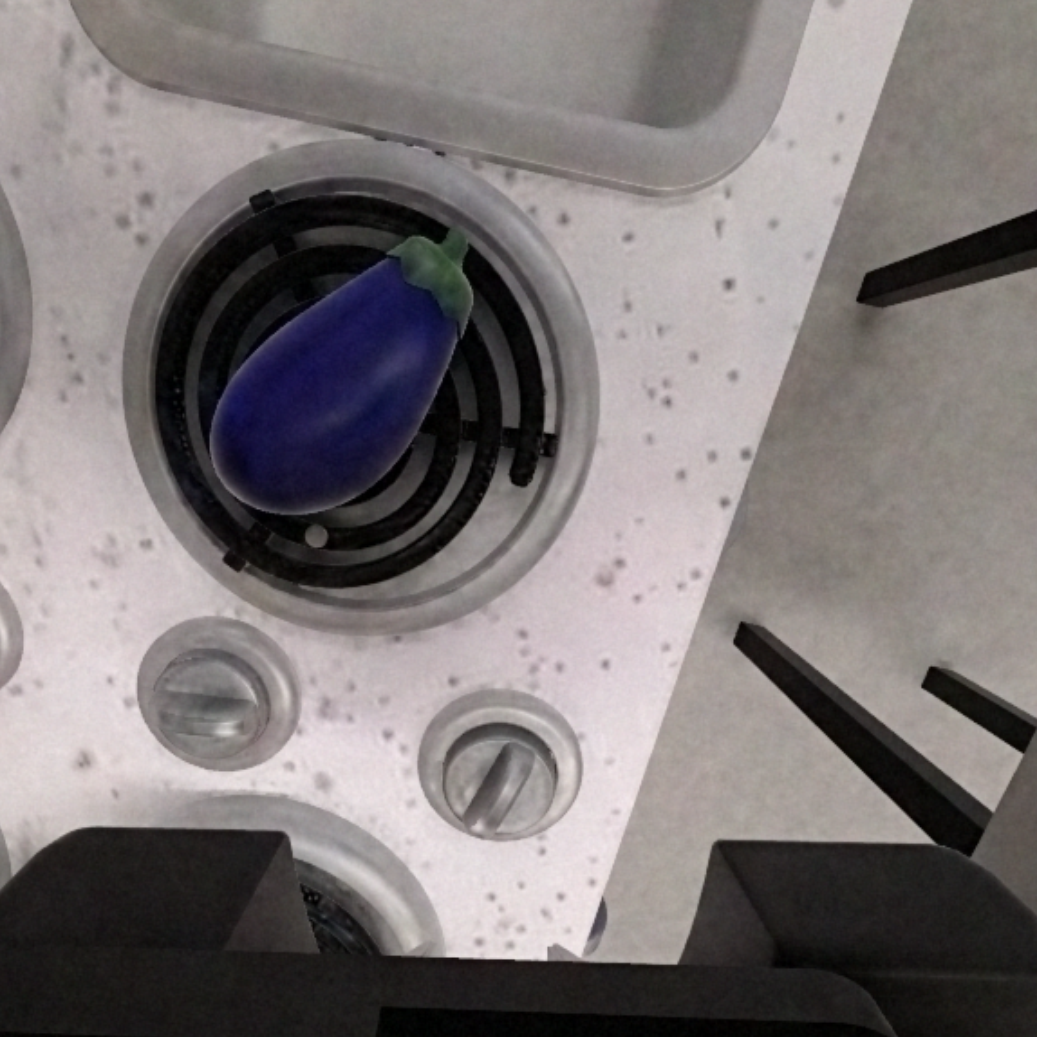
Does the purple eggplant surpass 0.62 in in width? Yes.
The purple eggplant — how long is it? Roughly 2.7 in.
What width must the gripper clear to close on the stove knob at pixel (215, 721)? Roughly 1.4 in.
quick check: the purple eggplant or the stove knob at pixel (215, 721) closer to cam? The purple eggplant.
